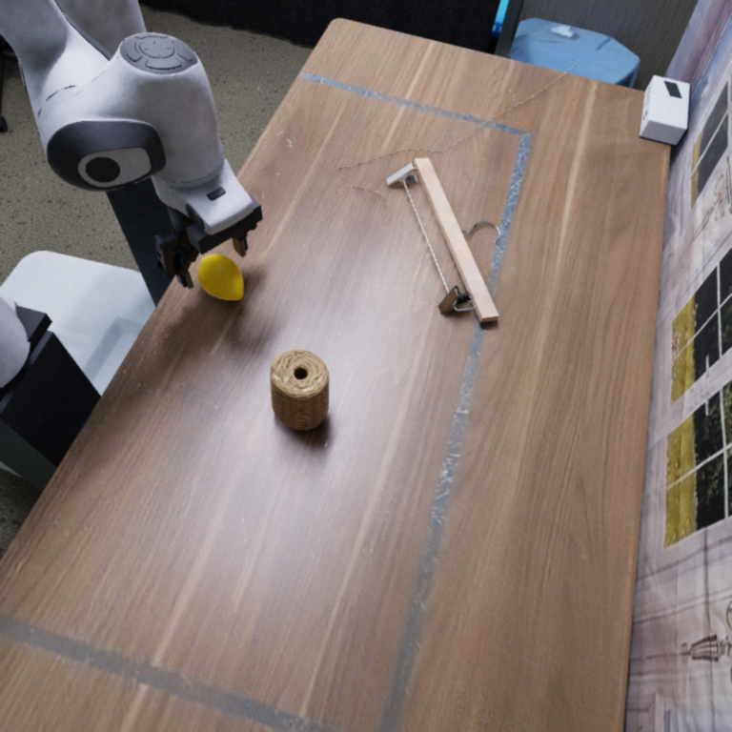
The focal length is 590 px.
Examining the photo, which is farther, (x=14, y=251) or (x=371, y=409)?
(x=14, y=251)

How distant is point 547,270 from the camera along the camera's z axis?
956 mm

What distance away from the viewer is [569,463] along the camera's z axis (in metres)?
0.793

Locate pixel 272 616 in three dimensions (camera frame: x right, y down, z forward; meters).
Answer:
(-0.108, 0.287, 0.679)

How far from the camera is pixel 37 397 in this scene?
854 mm

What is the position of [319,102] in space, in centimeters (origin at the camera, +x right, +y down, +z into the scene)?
(-8.8, -50.2, 112.7)

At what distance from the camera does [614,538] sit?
74.7 cm

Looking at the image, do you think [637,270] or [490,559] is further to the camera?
[637,270]

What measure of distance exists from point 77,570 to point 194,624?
155mm

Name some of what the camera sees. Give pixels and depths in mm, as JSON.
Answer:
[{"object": "white box", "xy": [664, 120], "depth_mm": 1094}, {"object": "wooden hanger", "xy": [475, 291], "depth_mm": 902}, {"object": "yellow lemon", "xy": [215, 271], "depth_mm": 845}]

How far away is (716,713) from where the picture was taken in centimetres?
52.4

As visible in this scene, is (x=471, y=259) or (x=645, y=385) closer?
(x=645, y=385)

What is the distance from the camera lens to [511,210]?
1.017 meters

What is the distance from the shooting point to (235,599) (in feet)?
2.252

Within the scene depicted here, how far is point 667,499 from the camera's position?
2.364 ft

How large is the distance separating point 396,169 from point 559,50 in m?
1.505

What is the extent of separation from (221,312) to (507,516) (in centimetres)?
49.6

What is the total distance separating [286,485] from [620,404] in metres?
0.482
